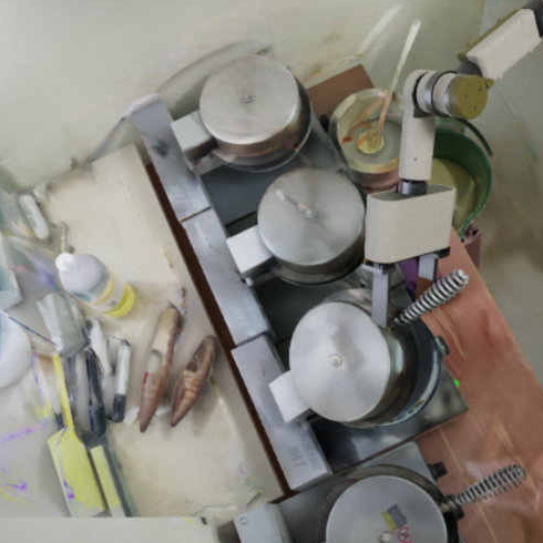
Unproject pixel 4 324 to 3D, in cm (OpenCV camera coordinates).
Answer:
(-46.4, 9.2, 136.9)

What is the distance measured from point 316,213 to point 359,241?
85 mm

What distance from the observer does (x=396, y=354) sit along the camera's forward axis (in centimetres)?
109.7

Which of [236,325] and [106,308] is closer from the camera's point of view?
[236,325]

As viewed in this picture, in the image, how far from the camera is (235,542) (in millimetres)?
1383

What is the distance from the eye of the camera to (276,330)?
1412 millimetres

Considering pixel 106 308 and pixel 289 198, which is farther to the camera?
pixel 106 308

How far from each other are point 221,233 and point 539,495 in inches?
28.61

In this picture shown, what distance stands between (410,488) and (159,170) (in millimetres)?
718

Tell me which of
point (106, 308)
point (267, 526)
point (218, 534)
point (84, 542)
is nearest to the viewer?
point (84, 542)

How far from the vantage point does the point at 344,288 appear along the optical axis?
1415 mm

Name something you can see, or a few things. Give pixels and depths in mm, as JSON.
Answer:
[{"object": "steel waffle iron", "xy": [245, 112], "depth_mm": 1368}, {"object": "yellow utensil", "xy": [80, 490], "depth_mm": 1326}]

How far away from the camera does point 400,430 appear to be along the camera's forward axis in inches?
52.06

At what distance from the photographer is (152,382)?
137.8 centimetres

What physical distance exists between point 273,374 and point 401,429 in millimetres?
245

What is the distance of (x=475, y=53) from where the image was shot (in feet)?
3.09

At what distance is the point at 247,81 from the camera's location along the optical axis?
138.6 centimetres

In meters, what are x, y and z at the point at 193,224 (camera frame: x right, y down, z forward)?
(-0.139, -0.084, 1.390)
